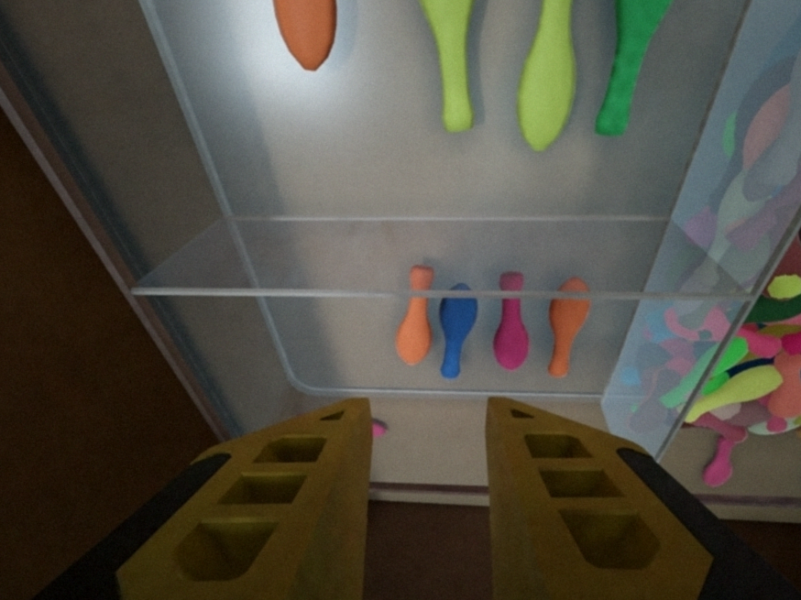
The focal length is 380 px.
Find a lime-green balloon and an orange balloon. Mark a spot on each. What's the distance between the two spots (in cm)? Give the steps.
Lime-green balloon: at (538, 86), depth ~ 9.9 cm
Orange balloon: at (416, 345), depth ~ 15.8 cm
Difference in the image plane ~ 7.7 cm
Depth difference = 15.8 - 9.9 = 5.9 cm
Straight-line distance = sqrt(difference in the image plane**2 + depth difference**2) = sqrt(7.7**2 + 5.9**2) = 9.7 cm
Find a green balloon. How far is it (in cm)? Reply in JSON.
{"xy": [641, 8], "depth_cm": 8.9}
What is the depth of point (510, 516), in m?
0.06
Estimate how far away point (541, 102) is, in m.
0.10
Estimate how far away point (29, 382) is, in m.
0.12
